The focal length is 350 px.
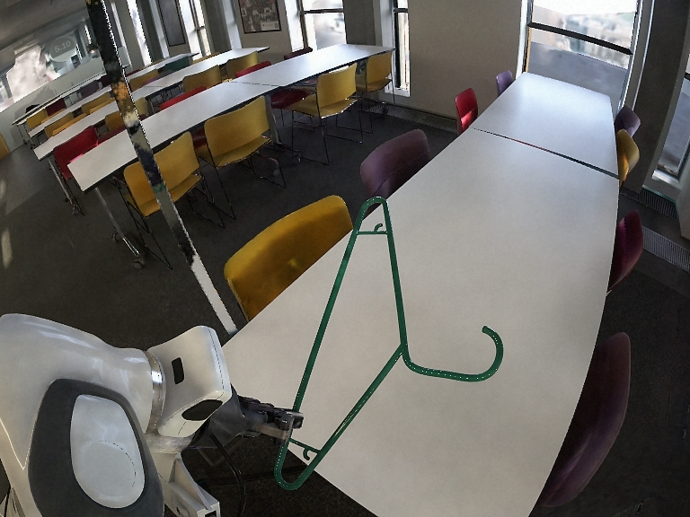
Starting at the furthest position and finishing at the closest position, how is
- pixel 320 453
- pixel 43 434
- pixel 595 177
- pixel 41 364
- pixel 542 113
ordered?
1. pixel 542 113
2. pixel 595 177
3. pixel 320 453
4. pixel 41 364
5. pixel 43 434

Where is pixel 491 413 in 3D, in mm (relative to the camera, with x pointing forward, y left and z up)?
(606, -292, -308)

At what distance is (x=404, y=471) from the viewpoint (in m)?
0.548

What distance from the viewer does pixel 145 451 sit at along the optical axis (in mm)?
162

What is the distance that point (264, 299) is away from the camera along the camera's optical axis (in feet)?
3.642

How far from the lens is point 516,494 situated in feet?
1.579

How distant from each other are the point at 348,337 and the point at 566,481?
584 mm

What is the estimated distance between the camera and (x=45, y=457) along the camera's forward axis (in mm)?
111

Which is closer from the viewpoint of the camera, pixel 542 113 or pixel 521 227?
pixel 521 227

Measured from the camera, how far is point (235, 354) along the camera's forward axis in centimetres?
76.2

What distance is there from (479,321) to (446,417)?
25.1 centimetres

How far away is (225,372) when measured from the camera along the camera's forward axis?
0.785 feet

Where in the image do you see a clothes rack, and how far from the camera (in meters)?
(115, 74), 0.374 meters

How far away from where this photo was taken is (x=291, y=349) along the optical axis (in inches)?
30.06

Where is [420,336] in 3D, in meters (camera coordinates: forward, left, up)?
(0.758, -0.170, -0.174)

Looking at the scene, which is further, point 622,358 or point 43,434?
point 622,358

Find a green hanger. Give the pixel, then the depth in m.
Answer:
[497, 338], 0.323 m

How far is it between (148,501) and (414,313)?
0.718m

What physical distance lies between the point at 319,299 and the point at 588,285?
73.5cm
